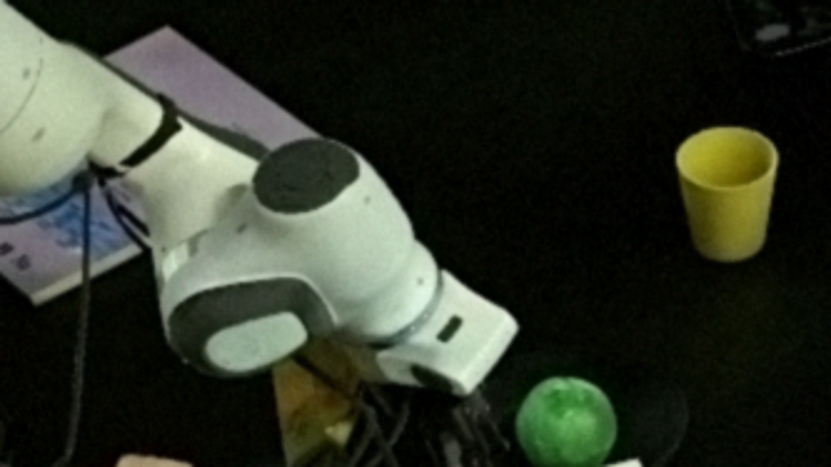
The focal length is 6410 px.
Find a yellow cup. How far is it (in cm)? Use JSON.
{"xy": [712, 173], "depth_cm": 498.2}
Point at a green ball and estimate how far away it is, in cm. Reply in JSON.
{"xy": [575, 423], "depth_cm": 474.4}
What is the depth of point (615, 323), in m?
4.927
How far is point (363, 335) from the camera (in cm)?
430.1
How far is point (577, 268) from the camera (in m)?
4.979
